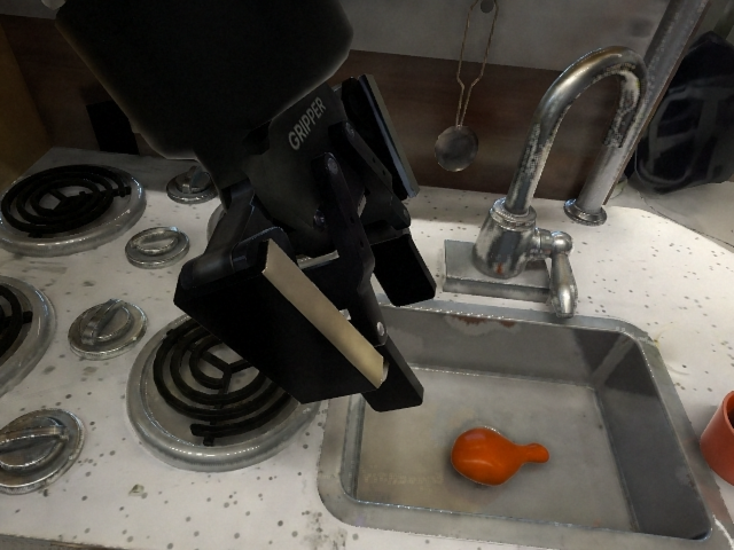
the orange toy @ [499, 462] observed depth (centimeters): 35.4
far object the tap lever @ [563, 244] vs the stove knob @ [29, 453]: tap lever
the hob knob @ [198, 177] observed depth (centimeters): 49.9
the point at [540, 107] distance from lens (centimeters): 32.8
the hanging spoon @ [451, 144] z-depth (centimeters): 44.0
